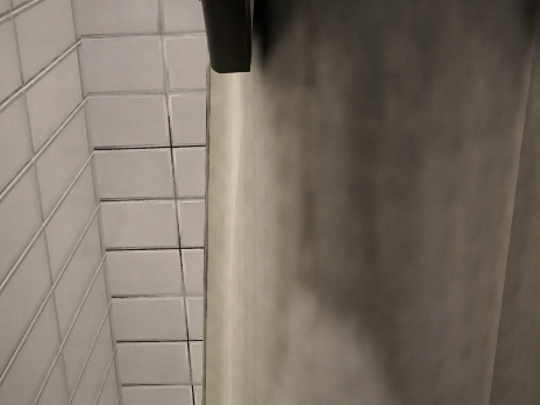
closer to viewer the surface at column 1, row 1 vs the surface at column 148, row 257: The surface at column 1, row 1.
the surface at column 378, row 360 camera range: 15.7 centimeters.
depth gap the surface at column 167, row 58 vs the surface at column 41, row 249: 19.9 centimeters.
